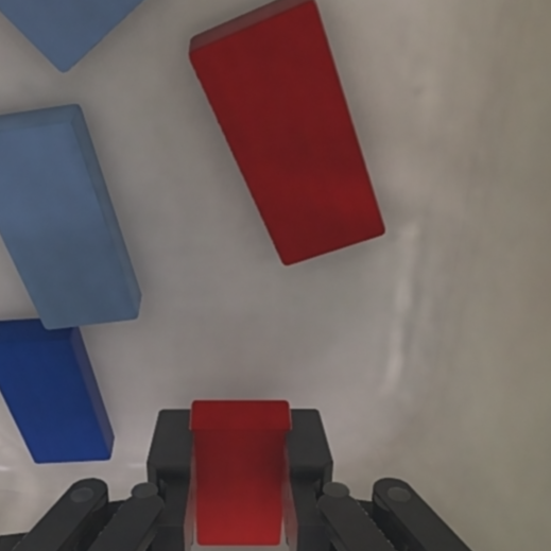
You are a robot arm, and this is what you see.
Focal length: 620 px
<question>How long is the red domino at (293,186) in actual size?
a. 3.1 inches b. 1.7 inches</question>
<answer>b.</answer>
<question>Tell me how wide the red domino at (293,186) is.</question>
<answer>0.8 inches</answer>
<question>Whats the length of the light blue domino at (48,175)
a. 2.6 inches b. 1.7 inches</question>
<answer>b.</answer>
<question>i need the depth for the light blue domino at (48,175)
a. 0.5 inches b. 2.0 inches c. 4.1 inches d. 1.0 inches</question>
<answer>c.</answer>
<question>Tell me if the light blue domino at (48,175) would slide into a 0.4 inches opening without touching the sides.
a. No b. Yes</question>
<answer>a.</answer>
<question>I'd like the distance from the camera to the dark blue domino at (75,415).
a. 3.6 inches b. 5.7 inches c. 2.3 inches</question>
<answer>b.</answer>
